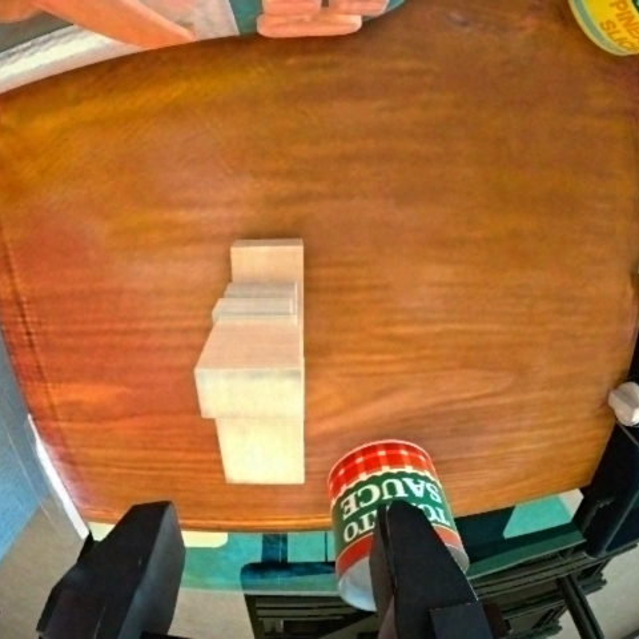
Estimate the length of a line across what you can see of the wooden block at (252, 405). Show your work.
Physical size ≈ 2.9 cm
Endpoints: (200, 405), (303, 405)
Size in pixels = 303 − 200 = 103 px
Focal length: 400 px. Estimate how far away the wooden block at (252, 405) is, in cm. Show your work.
Depth = focal length × physical size ÷ size in pixels = 400 × 2.9 ÷ 103 = 11.3 cm
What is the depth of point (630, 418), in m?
0.194
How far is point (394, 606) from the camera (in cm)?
6.4
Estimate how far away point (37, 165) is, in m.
0.161
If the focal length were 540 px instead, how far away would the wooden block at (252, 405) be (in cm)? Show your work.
Depth = focal length × physical size ÷ size in pixels = 540 × 2.9 ÷ 103 = 15.2 cm
